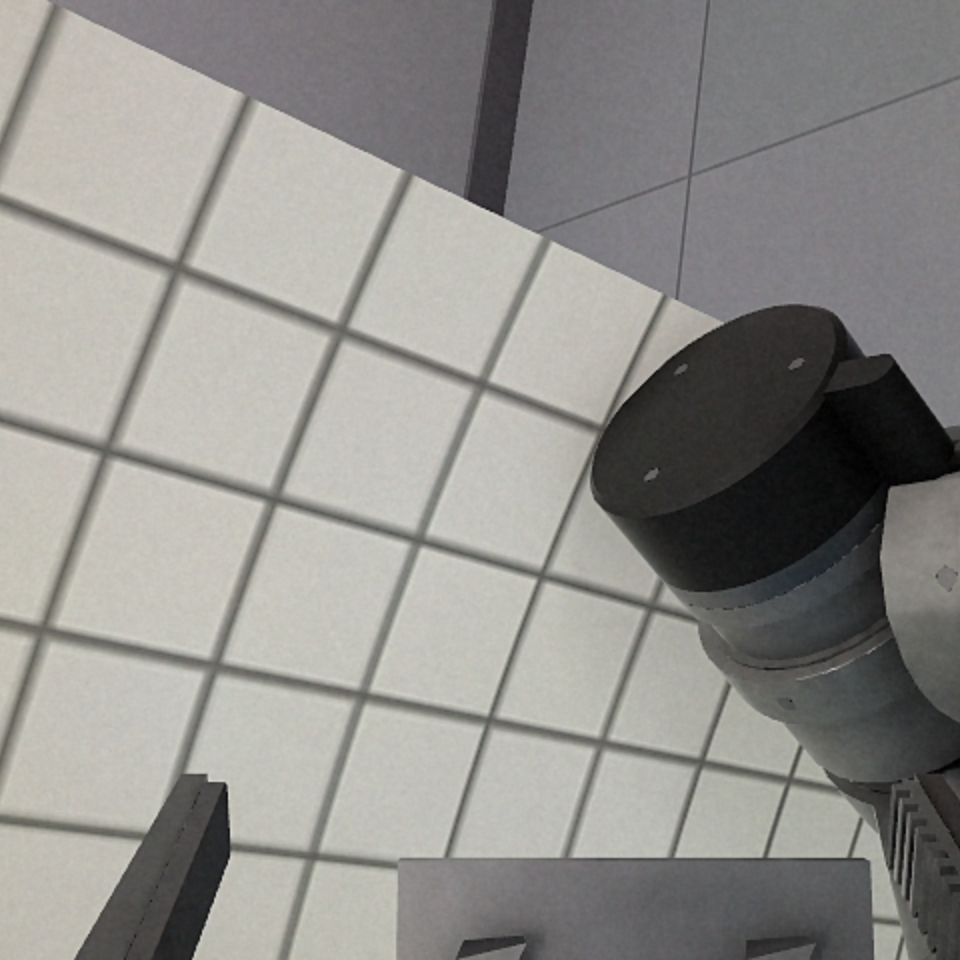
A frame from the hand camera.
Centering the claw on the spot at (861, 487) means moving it 7.4 centimeters right and 1.0 centimeters up.
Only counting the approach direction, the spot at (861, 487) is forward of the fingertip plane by 13.8 centimeters.
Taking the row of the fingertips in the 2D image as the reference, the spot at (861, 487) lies above it.
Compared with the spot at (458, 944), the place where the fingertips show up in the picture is higher.
